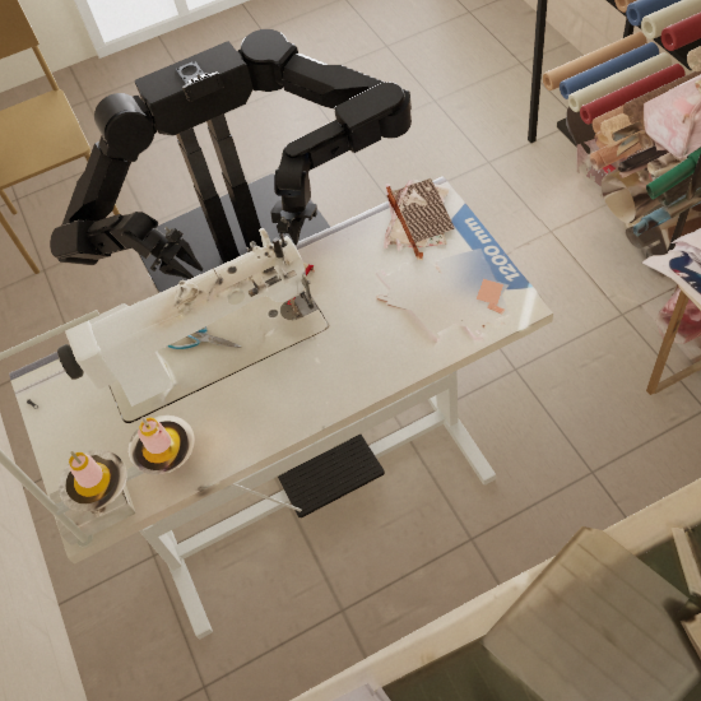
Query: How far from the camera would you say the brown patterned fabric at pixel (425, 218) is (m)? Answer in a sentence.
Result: The image puts the brown patterned fabric at pixel (425, 218) at a depth of 2.21 metres.
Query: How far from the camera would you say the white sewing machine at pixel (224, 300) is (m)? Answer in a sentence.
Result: The image puts the white sewing machine at pixel (224, 300) at a depth of 1.90 metres.
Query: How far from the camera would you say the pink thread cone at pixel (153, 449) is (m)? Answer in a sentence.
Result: The image puts the pink thread cone at pixel (153, 449) at a depth of 1.68 metres.
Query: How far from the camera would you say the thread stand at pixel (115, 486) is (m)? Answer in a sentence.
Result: The image puts the thread stand at pixel (115, 486) at a depth of 1.69 metres.
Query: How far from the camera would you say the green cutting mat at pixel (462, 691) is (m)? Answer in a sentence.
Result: The image puts the green cutting mat at pixel (462, 691) at a depth of 1.47 metres.
